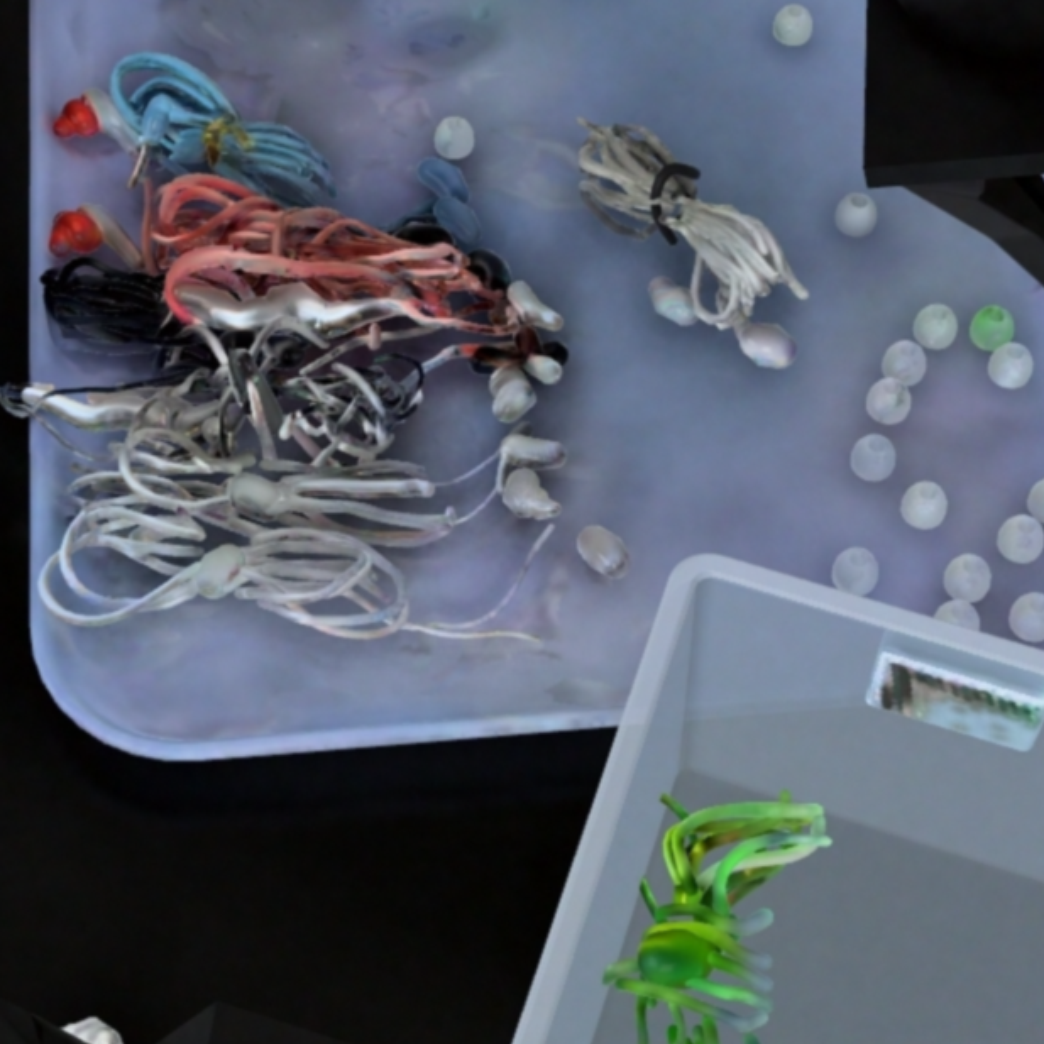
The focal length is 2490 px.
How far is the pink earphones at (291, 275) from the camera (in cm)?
63.9
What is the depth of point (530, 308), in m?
0.603
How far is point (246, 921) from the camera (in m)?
0.533
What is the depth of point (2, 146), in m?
0.666
